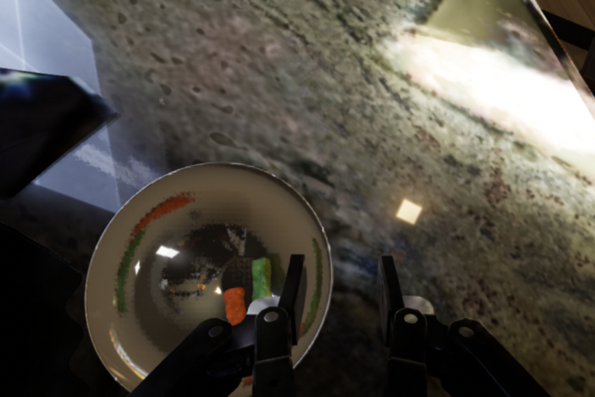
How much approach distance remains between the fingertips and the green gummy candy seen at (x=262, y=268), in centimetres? About 4.1 centimetres
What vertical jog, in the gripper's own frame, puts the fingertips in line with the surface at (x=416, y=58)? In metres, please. Up by 0.091 metres
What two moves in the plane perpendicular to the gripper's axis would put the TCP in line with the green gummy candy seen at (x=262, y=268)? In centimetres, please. Left by 5.3 centimetres, down by 3.0 centimetres
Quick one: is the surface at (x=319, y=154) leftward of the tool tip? Yes
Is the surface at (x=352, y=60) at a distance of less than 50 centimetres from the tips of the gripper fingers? Yes
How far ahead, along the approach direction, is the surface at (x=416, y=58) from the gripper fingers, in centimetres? About 16.4 centimetres
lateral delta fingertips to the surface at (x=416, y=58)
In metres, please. Right by 0.061 metres
